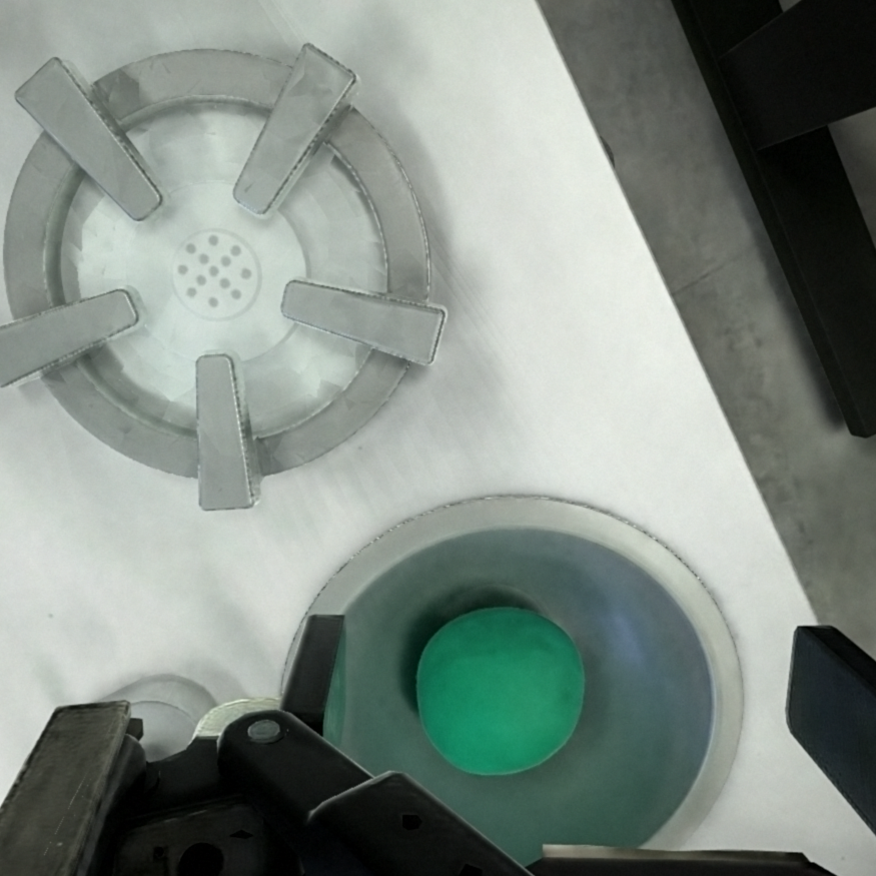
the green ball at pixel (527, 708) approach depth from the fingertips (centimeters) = 11.0
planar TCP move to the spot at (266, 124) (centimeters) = left by 7.1, up by 11.5
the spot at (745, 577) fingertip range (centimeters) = 14.0
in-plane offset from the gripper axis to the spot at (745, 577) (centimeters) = right by 8.5, down by 3.0
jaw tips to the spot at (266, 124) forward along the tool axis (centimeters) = 7.9
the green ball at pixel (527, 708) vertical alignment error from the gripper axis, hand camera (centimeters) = down by 8.1
